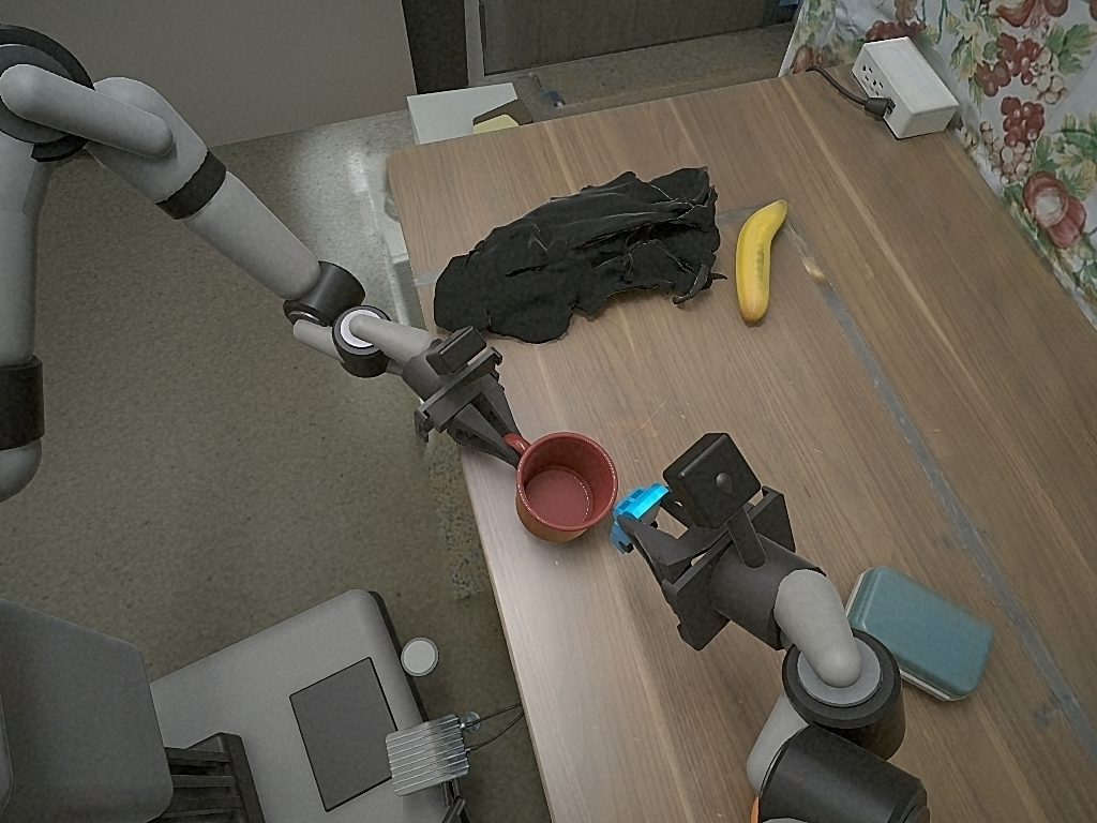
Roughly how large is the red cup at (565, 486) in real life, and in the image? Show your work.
Actual span ≈ 9.9 cm
Endpoints: (556, 432), (574, 537)
Apparent span = sqrt((574 - 556)^2 + (537 - 432)^2) = 107 px
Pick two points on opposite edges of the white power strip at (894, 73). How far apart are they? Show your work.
Actual span ≈ 15.1 cm
Endpoints: (872, 41), (934, 132)
Apparent span = sqrt((934 - 872)^2 + (132 - 41)^2) = 110 px
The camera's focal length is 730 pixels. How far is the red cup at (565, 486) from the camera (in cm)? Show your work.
Depth = focal length * actual span / apparent span = 730 * 9.9 / 107 = 67.5 cm
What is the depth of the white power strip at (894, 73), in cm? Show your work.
Depth = focal length * actual span / apparent span = 730 * 15.1 / 110 = 100.2 cm
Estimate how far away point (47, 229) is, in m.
1.987
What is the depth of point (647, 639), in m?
0.681
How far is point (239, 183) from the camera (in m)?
0.632
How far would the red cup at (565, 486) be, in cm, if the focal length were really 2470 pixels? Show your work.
Depth = focal length * actual span / apparent span = 2470 * 9.9 / 107 = 228.5 cm
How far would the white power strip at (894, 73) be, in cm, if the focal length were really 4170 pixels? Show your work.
Depth = focal length * actual span / apparent span = 4170 * 15.1 / 110 = 572.4 cm
